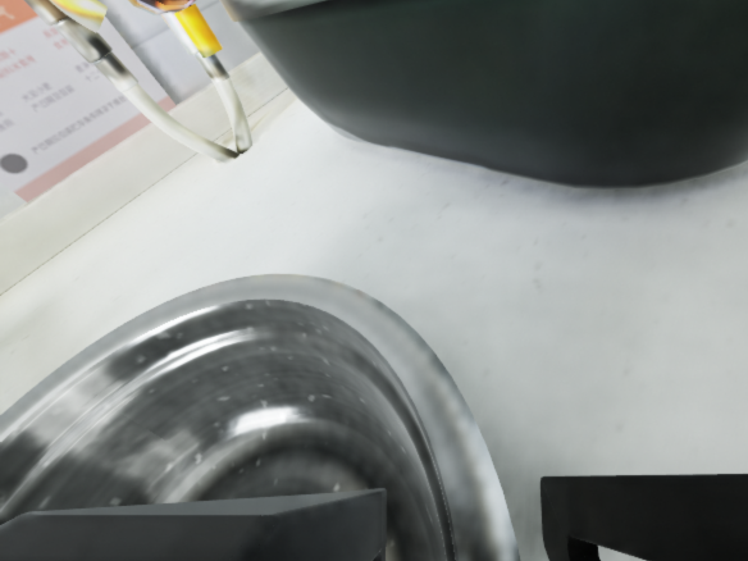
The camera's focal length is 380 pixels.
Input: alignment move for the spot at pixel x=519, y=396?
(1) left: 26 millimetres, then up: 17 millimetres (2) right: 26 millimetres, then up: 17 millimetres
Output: (2) right: 26 millimetres, then up: 17 millimetres
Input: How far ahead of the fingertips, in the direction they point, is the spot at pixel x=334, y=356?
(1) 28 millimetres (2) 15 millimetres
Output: (1) 28 millimetres
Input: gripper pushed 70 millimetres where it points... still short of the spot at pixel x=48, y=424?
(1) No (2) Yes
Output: (1) No
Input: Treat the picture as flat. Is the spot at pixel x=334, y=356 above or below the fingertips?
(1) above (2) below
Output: (1) above
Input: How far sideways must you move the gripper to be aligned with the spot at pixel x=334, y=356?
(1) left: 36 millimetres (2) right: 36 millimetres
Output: (1) left: 36 millimetres
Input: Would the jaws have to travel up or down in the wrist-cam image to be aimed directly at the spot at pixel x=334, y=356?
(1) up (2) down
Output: (1) up
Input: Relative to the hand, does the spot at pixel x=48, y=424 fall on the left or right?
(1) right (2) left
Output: (2) left
